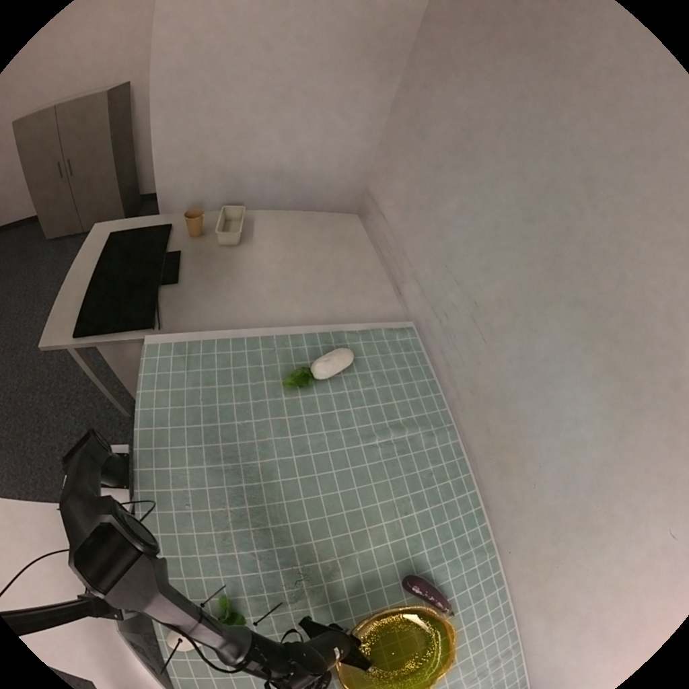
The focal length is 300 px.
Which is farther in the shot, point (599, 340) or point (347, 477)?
point (347, 477)

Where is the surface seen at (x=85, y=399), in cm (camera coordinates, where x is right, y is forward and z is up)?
(-137.4, 116.6, -29.1)

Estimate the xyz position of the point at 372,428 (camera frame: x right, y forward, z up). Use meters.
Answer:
(0.067, 0.700, -0.200)

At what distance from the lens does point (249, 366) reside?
0.718 metres

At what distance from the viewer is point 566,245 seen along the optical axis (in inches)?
16.44

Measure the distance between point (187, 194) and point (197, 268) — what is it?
0.414 metres

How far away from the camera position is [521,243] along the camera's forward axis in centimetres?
51.9

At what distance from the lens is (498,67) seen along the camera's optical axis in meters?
0.428

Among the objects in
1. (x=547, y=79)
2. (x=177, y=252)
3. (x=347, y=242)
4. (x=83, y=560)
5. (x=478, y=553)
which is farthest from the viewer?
(x=347, y=242)

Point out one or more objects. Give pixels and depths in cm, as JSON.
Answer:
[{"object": "black rectangular slab", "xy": [130, 260], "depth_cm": 83.9}, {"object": "white tub", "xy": [225, 234], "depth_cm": 95.4}, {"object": "small black slab", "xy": [171, 278], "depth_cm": 84.1}, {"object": "white radish", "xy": [318, 369], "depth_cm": 71.3}]

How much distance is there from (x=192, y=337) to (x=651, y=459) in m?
1.004

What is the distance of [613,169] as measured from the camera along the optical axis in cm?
28.9

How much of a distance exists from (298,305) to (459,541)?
0.790m

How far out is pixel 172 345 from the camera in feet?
2.279

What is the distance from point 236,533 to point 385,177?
3.968 ft

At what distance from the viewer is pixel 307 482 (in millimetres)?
591

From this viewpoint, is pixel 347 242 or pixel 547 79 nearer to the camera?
pixel 547 79

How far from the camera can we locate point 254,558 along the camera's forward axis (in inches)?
18.48
